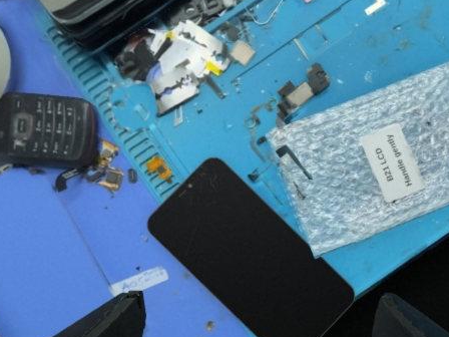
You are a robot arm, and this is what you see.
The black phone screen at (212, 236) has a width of seventy-two millimetres.
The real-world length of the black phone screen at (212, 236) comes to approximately one hundred forty-four millimetres.
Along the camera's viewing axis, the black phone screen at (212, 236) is two hundred fifty-eight millimetres out.
